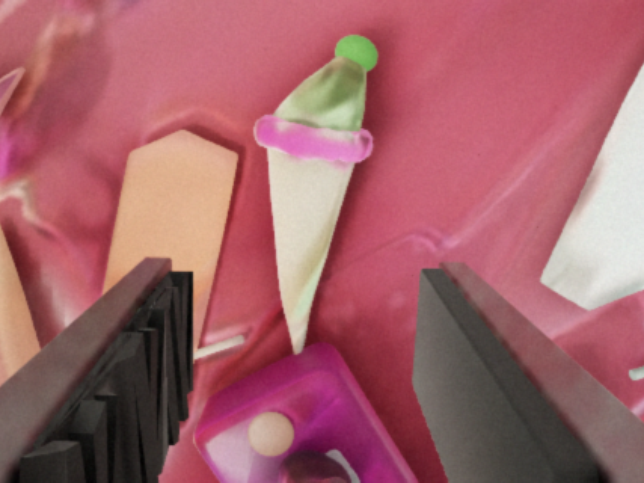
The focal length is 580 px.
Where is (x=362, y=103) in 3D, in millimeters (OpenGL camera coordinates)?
(14, 46, -195)

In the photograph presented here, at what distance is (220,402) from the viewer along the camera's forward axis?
0.695 feet

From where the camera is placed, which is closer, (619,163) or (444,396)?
(444,396)

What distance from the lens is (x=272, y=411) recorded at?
19.5cm

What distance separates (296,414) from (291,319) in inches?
1.39

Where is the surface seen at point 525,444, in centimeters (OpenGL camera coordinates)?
(1.6, -1.6, -4.5)

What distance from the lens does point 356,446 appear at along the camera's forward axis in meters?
0.198

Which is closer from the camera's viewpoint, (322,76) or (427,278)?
(427,278)

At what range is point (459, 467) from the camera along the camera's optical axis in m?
0.063

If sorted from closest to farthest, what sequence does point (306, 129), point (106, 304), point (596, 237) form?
point (106, 304) → point (306, 129) → point (596, 237)

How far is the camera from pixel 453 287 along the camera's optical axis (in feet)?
0.250

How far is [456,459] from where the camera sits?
0.064 metres

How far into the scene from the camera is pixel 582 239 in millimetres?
206

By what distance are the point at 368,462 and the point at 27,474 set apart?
0.573ft

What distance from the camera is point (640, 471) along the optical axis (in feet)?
0.127

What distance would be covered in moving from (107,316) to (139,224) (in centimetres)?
16.0

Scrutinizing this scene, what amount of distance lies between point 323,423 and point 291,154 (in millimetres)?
90
